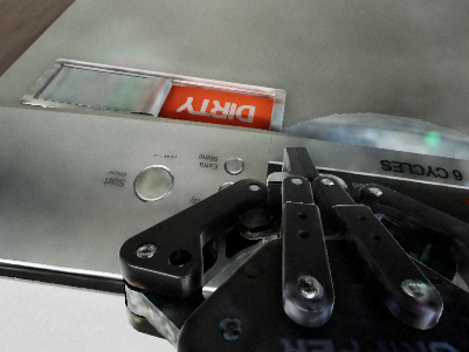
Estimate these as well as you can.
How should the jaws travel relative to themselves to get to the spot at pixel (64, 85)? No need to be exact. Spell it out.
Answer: left by six inches / up by one inch / forward by three inches
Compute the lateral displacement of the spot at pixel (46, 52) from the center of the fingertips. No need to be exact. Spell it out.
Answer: left by seven inches
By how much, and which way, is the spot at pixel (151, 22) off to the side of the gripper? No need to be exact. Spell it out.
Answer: left by four inches
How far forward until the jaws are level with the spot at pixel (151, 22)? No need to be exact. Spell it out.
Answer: six inches
